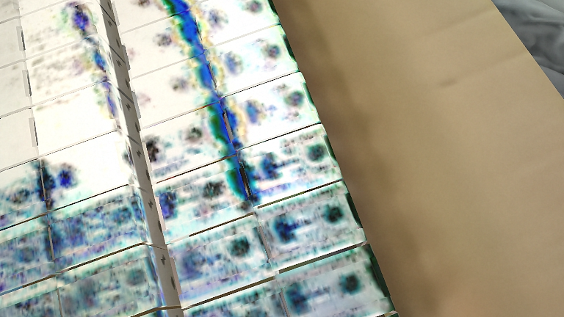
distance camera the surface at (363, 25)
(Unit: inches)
7.8
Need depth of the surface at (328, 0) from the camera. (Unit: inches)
8.0
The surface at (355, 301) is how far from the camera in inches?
5.2
